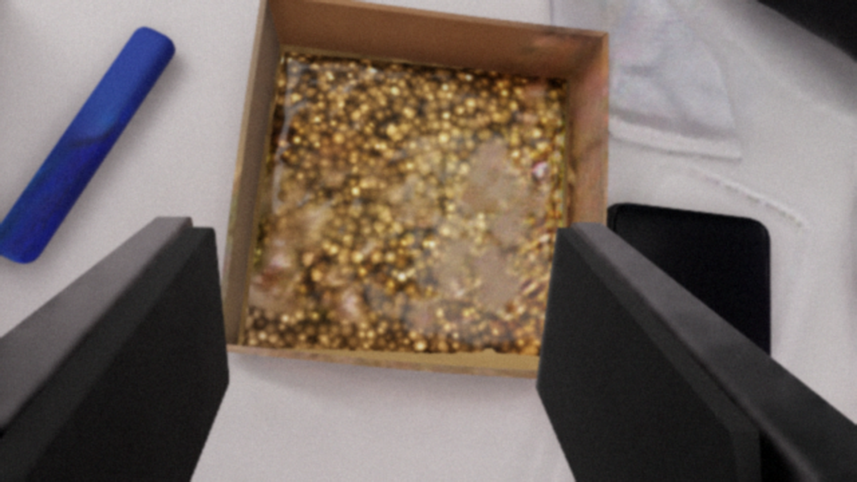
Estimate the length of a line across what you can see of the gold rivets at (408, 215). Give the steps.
True span ≈ 13.2 cm
Edges: (395, 352), (423, 65)
Apparent span = √((423 - 395)² + (352 - 65)²) = 288 px
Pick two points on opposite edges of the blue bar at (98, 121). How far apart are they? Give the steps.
True span ≈ 11.4 cm
Edges: (7, 258), (159, 32)
Apparent span = √((159 - 7)² + (258 - 32)²) = 272 px
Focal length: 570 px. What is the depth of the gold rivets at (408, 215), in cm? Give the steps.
Depth = focal length · true span / apparent span = 570 · 13.2 / 288 = 26.1 cm
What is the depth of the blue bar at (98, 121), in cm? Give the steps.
Depth = focal length · true span / apparent span = 570 · 11.4 / 272 = 23.9 cm
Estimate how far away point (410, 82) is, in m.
0.268
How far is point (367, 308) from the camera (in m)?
0.248
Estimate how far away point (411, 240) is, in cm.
25.4
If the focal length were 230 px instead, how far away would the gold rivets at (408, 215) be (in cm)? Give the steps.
Depth = focal length · true span / apparent span = 230 · 13.2 / 288 = 10.5 cm
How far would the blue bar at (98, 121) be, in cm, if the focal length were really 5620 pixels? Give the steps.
Depth = focal length · true span / apparent span = 5620 · 11.4 / 272 = 235.5 cm
